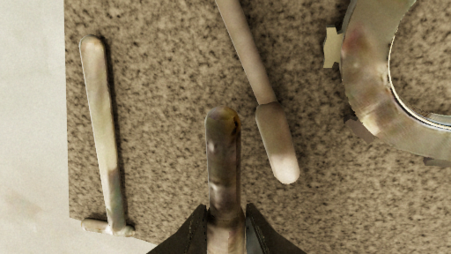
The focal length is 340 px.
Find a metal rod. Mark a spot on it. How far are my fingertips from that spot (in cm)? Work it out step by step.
Where the fingertips would meet: pixel (225, 200), depth ≈ 14.2 cm
Metal rod: pixel (232, 220), depth ≈ 13.4 cm
Ahead = object depth - fingertip depth = 13.4 - 14.2 = -0.8 cm
Right of the fingertips ≈ 0.3 cm
Down from the fingertips ≈ 0.6 cm
Total distance = √(ahead² + right² + down²) = √((-0.8)² + 0.3² + 0.6²) = 1.0 cm
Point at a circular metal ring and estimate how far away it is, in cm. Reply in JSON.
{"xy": [383, 113], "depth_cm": 15.4}
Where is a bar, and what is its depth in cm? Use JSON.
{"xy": [92, 63], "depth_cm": 16.5}
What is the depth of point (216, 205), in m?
0.131
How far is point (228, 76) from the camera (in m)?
0.169
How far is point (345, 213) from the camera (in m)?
0.209
